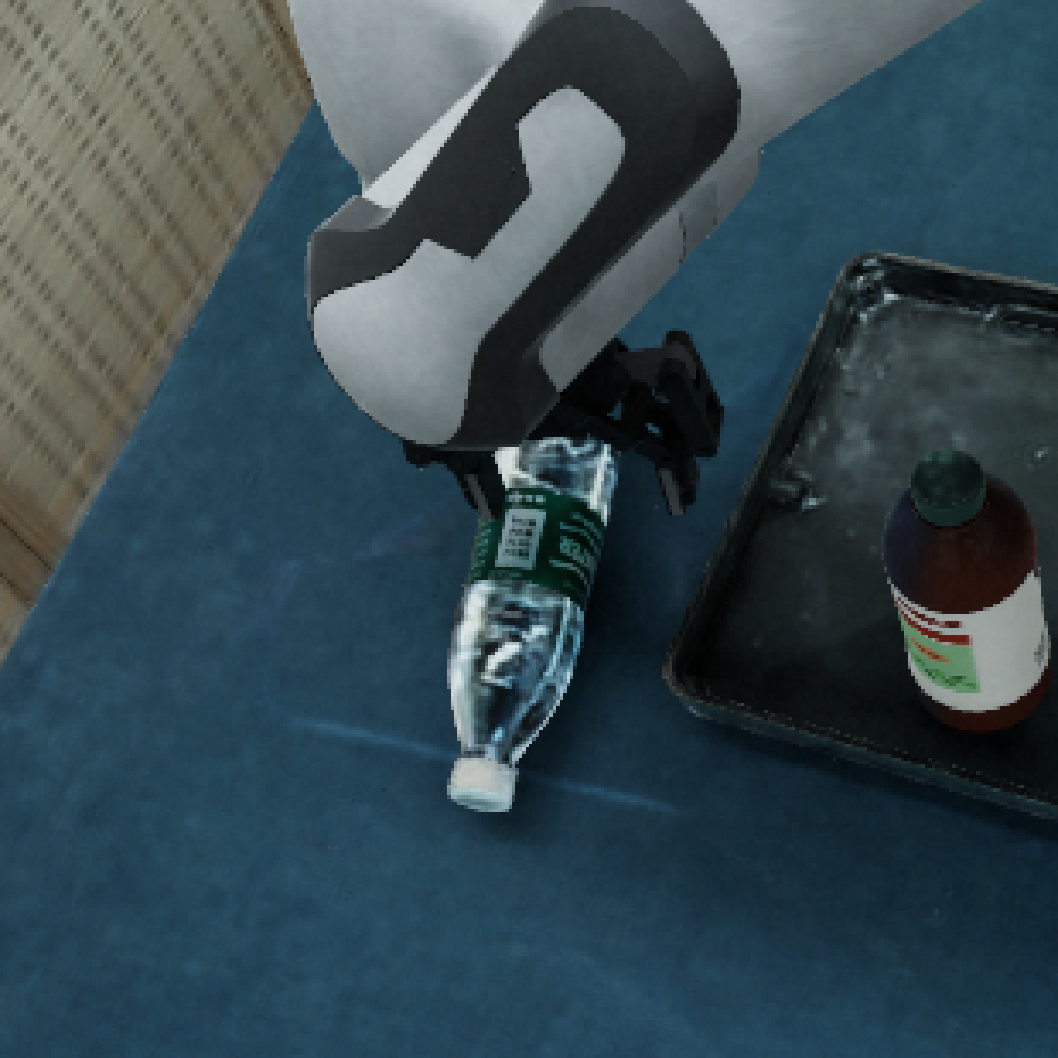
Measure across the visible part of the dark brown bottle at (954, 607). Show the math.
Physical size ≈ 6.2 cm
Edge pixels: (901, 617), (1040, 592)
Size in pixels = sqrt((1040 - 901)^2 + (617 - 592)^2) = 141 px
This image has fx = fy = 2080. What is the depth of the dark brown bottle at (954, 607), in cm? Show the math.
Distance from the camera = focal length * physical size / size in pixels = 2080 * 6.2 / 141 = 91.5 cm
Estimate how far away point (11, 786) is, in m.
1.16
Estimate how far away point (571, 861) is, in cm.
105.2
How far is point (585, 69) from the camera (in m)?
0.55
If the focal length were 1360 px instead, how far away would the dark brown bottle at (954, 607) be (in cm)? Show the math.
Distance from the camera = focal length * physical size / size in pixels = 1360 * 6.2 / 141 = 59.8 cm
